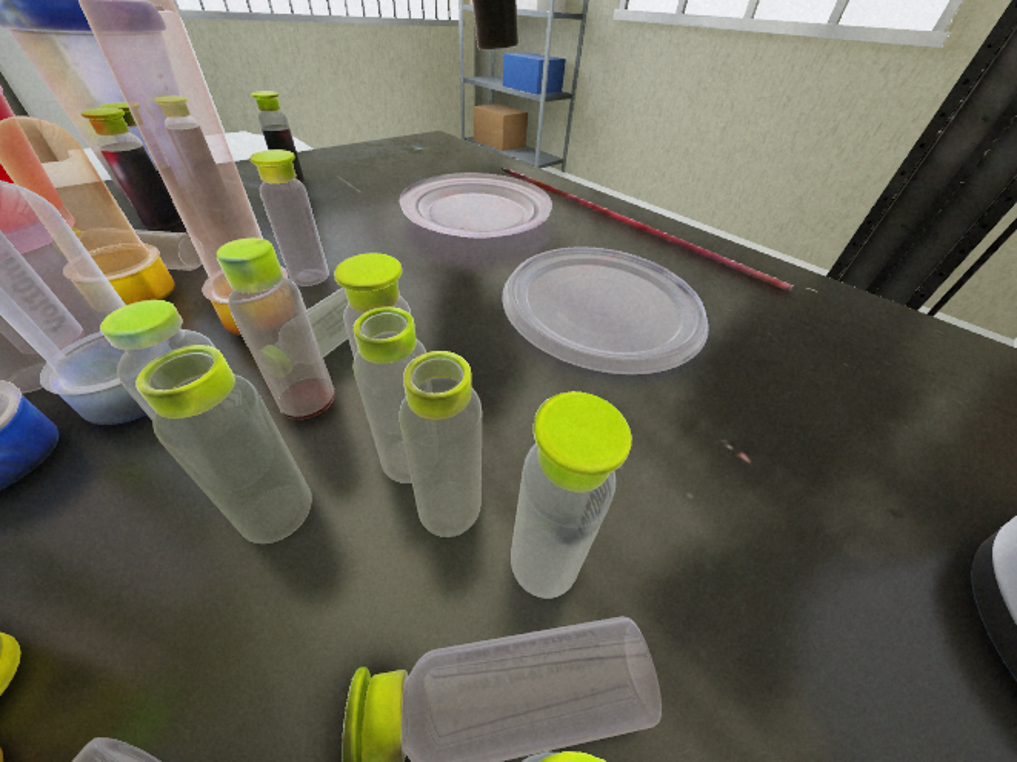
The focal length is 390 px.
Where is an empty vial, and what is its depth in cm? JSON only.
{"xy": [614, 685], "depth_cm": 7.3}
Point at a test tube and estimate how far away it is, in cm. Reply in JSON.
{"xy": [17, 233], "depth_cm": 9.5}
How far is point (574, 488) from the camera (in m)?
0.066
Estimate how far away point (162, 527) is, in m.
0.106
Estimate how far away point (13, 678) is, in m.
0.082
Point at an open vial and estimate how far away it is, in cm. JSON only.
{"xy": [245, 444], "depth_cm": 8.2}
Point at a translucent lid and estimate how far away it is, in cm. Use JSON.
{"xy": [548, 297], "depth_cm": 19.8}
